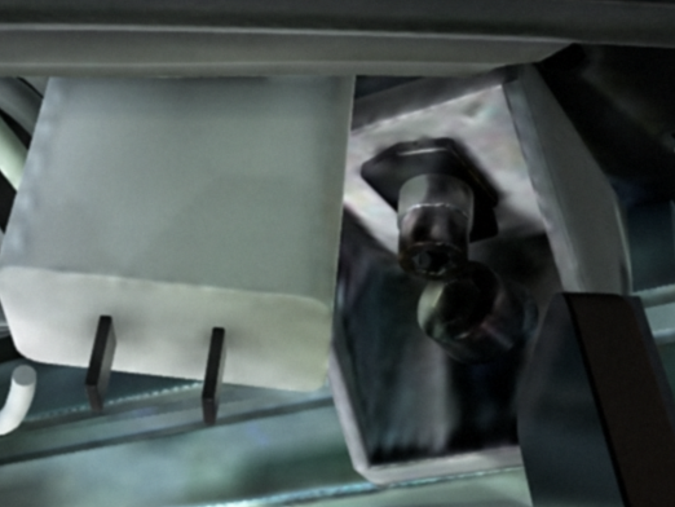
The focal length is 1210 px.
The range from the camera to the white charger @ (x=145, y=256) is 5.0 inches.
Of pixel (x=507, y=8) and pixel (x=279, y=290), the shallower in depth is pixel (x=507, y=8).
Pixel (x=250, y=285) has a depth from the camera of 5.0 inches.
When pixel (x=202, y=494) and pixel (x=462, y=170) are compared by distance to the camera, the closer is pixel (x=462, y=170).
Pixel (x=414, y=210) lies at roughly 6.6 inches from the camera.
Measured in 3D, the distance from the white charger @ (x=145, y=256) to pixel (x=414, y=210) is 2.0 inches.
